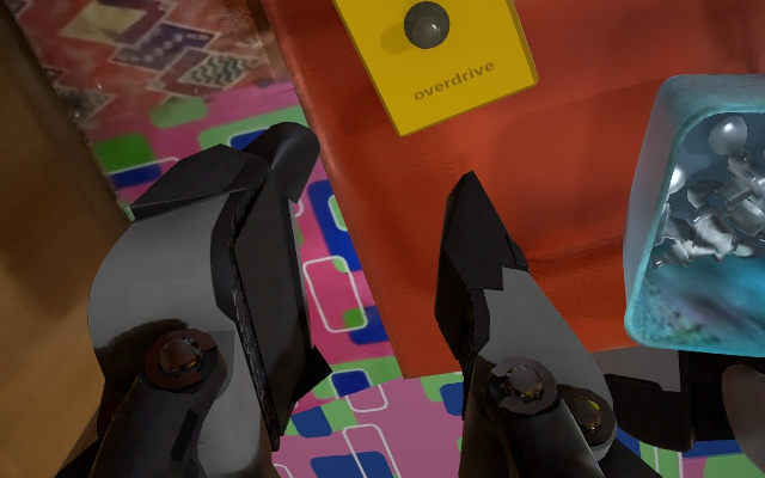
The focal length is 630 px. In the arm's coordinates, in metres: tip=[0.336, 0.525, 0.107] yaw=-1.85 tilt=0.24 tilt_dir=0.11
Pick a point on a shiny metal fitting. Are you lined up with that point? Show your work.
Shiny metal fitting: pixel (734, 194)
Where the gripper would land: (412, 39)
Gap right in the image ≈ 0.135 m
Gap up in the image ≈ -0.065 m
Image right, in the arm's axes = (cos(yaw), sin(yaw)) = (cos(-1.85), sin(-1.85)) = (-0.276, -0.961)
Image up, in the arm's axes = (-sin(yaw), cos(yaw)) = (0.961, -0.276)
Move = gap right * image right + gap up * image up = 0.135 * (-0.276, -0.961) + (-0.065) * (0.961, -0.276) = (-0.100, -0.112) m
Target = tip + move = (0.336, 0.525) + (-0.100, -0.112) = (0.236, 0.413) m
Distance to move = sqrt((-0.100)^2 + (-0.112)^2) = 0.150 m
Lined up (within 0.02 m)? 0.150 >= 0.02, so no
